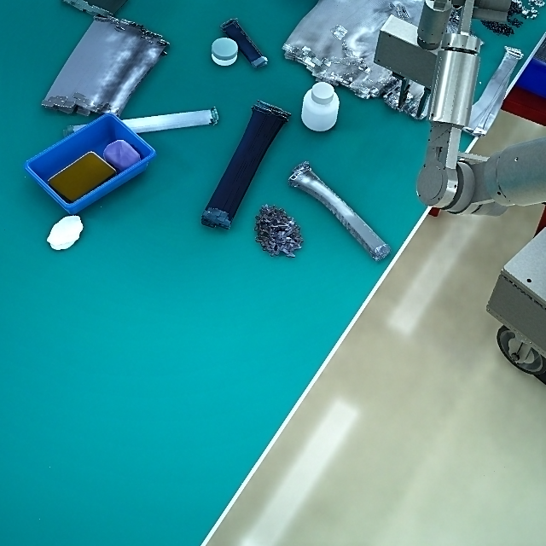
The white plastic bottle at (311, 114) appears at a camera distance of 2.22 m.
Comparing pixel (45, 502) and pixel (4, 185), the more distant object is pixel (4, 185).
Looking at pixel (187, 172) and pixel (420, 275), what sits nearer the lens is pixel (187, 172).
